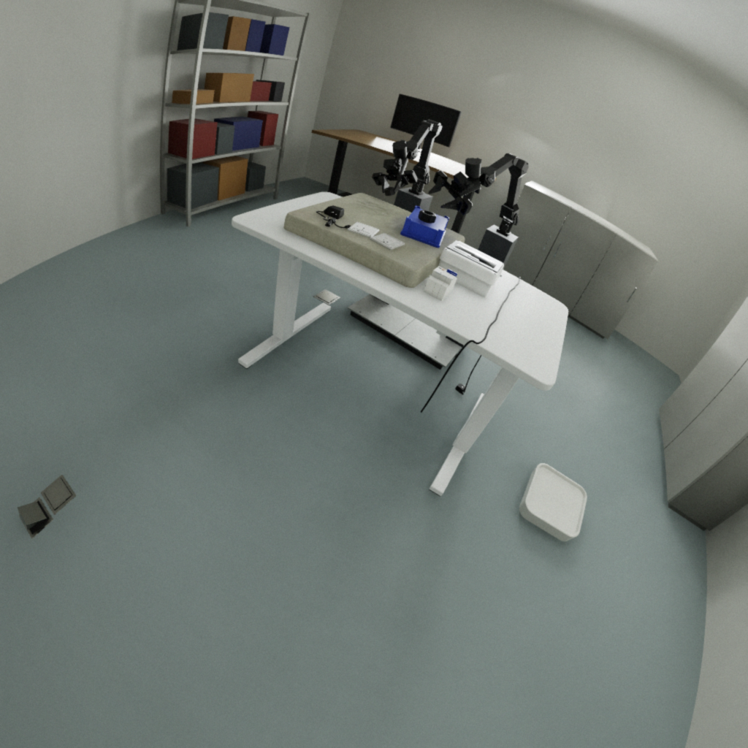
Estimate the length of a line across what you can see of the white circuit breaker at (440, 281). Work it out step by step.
Physical size ≈ 9.9 cm
Edge pixels: (433, 297), (448, 268)
Size in the image = √((448 - 433)² + (297 - 268)²) = 33 px
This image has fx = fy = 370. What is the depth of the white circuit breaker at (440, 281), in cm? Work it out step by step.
Depth = focal length · physical size / size in the image = 370 · 9.9 / 33 = 111.0 cm
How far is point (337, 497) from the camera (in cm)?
128.3
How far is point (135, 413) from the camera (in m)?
1.291
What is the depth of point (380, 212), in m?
1.343
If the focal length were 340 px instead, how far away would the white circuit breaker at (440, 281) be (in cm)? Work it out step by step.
Depth = focal length · physical size / size in the image = 340 · 9.9 / 33 = 102.0 cm
